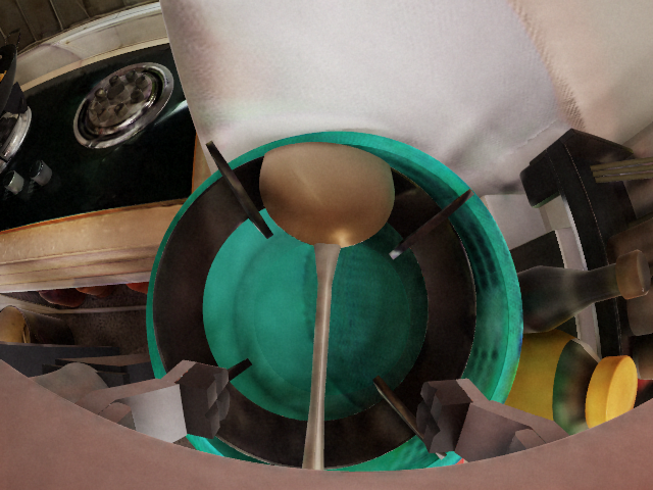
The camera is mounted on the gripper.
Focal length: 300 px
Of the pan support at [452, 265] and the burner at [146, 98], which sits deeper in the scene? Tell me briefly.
The burner is more distant.
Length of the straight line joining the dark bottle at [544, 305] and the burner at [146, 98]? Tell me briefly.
approx 0.659 m
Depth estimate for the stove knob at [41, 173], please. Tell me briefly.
0.345 m or so.
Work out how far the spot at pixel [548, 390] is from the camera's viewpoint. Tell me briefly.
Somewhere near 0.178 m.
